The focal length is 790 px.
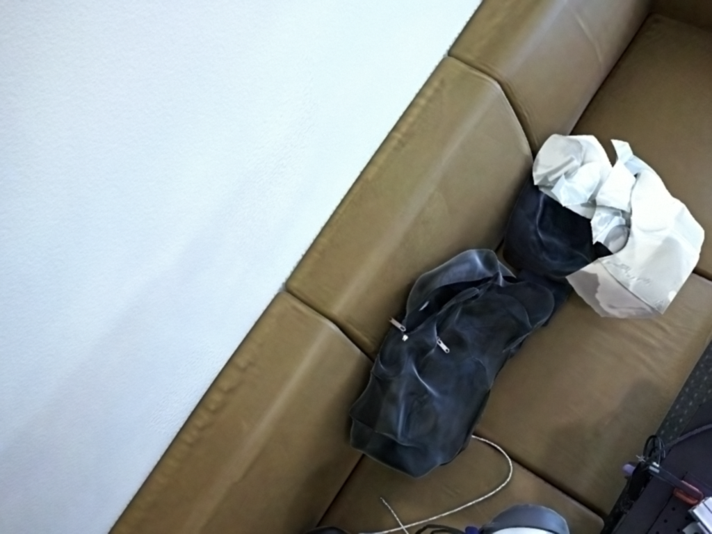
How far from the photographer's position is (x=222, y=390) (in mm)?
1474

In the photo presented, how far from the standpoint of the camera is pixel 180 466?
1.447m

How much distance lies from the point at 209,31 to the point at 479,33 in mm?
842

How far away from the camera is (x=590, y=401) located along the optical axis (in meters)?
1.752

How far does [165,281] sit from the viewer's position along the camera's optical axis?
3.755ft

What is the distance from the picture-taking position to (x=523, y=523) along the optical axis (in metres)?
1.042

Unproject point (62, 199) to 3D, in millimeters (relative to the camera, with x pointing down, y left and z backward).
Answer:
(-73, 319, -861)

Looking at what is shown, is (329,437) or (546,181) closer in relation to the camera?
(329,437)

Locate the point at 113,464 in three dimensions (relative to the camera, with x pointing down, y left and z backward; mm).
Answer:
(328, 402, -1313)

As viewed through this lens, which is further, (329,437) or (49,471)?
(329,437)

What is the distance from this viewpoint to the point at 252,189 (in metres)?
1.224

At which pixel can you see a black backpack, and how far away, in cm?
[445,317], 162.3 cm

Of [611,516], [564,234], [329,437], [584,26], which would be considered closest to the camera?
[329,437]

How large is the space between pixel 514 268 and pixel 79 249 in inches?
46.68

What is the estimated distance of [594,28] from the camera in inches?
68.25

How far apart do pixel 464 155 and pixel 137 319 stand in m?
0.768

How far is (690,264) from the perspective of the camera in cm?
157.5

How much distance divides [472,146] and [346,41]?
18.09 inches
